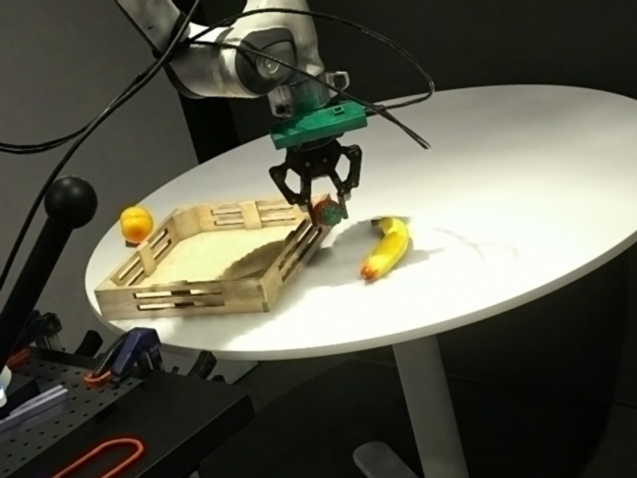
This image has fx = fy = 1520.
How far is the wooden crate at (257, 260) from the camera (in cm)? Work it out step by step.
Actual span: about 30.5 cm
Edges: (120, 262), (314, 252)
Span in pixels = sqrt((314 - 120)^2 + (262 - 252)^2) = 194 px
Distance = focal length * actual span / span in pixels = 1520 * 30.5 / 194 = 239.0 cm
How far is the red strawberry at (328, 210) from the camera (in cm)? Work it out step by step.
Actual span: about 4.0 cm
Edges: (328, 199), (328, 227)
Span in pixels = 227 - 199 = 28 px
Distance = focal length * actual span / span in pixels = 1520 * 4.0 / 28 = 217.1 cm
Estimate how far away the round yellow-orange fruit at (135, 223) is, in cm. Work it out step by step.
Actual span: about 5.8 cm
Edges: (123, 236), (147, 211)
Span in pixels = sqrt((147 - 123)^2 + (236 - 211)^2) = 35 px
Distance = focal length * actual span / span in pixels = 1520 * 5.8 / 35 = 251.9 cm
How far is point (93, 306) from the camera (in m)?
2.382
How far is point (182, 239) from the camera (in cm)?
253.0
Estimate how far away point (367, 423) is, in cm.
336.0
